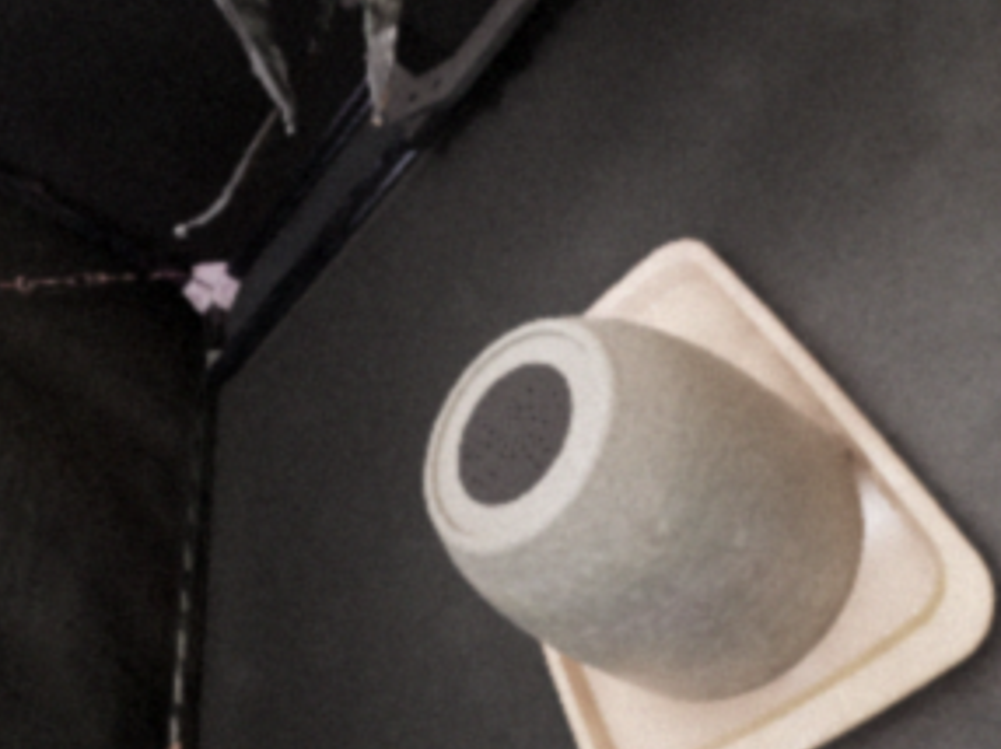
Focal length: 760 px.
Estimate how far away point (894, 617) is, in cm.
23.5
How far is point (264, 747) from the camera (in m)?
0.475
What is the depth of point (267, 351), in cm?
73.0
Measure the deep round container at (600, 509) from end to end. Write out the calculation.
Physical span ≈ 14.4 cm
Edge pixels: (444, 407), (843, 606)
Span in pixels = √((843 − 444)² + (606 − 407)²) = 446 px
